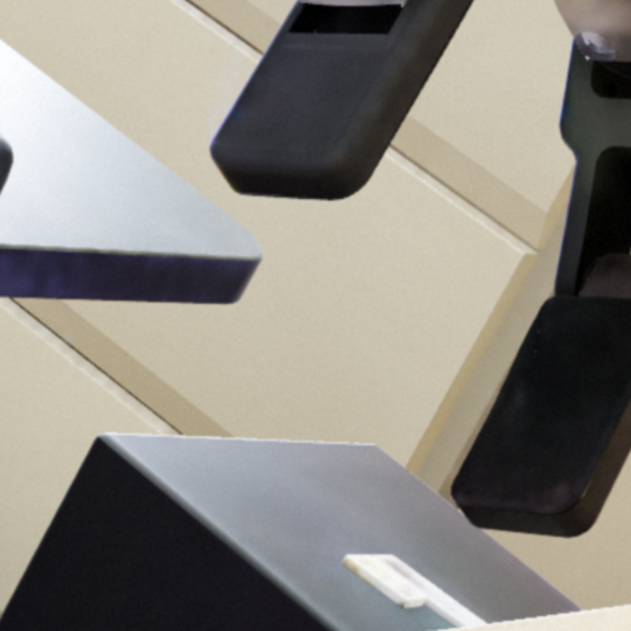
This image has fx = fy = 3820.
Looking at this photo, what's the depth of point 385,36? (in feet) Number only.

1.6

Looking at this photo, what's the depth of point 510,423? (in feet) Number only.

1.8

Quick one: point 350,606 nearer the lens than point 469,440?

yep

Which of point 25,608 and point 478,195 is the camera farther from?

point 478,195

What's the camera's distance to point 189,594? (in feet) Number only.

5.6

